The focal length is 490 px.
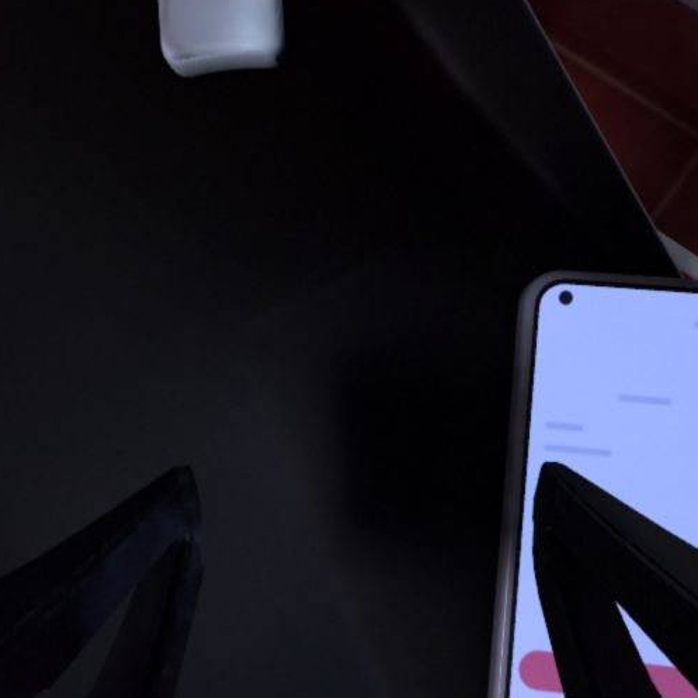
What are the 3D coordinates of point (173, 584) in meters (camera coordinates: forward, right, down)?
(0.088, -0.032, 0.043)

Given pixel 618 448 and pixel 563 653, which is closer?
pixel 563 653

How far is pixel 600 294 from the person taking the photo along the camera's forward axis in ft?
0.538

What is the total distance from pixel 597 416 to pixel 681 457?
0.095 feet

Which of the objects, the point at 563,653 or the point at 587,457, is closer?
the point at 563,653

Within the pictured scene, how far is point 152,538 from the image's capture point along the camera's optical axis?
77 mm

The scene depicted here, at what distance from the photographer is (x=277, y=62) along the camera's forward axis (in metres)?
0.181

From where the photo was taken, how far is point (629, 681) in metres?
0.075

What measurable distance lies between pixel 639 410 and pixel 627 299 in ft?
0.119

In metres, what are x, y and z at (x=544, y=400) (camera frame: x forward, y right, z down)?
(0.162, 0.064, 0.017)

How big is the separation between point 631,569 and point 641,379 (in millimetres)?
116

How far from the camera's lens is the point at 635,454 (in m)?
0.160

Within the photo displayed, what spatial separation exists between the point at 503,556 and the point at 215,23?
20.5 cm

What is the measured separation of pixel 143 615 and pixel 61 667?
0.100ft

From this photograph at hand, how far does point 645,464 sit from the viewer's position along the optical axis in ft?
0.523

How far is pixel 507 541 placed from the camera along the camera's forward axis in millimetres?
161

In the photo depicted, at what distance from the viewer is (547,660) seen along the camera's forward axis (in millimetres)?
156

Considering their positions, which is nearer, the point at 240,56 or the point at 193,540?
the point at 193,540

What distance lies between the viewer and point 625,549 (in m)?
0.064

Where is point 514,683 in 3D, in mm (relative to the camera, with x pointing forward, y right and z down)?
(156, 53, 108)

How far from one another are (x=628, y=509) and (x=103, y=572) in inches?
3.00
